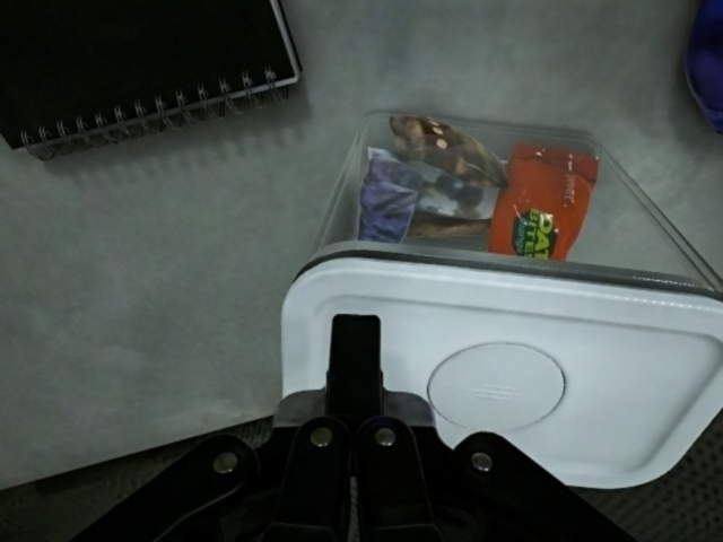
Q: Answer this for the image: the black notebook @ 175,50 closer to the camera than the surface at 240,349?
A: yep
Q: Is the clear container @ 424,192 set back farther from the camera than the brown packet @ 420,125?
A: nope
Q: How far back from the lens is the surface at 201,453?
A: It's about 4.0 inches away.
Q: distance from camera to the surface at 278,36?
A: About 10.0 inches from the camera.
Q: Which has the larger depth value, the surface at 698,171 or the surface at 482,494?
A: The surface at 698,171, by depth.
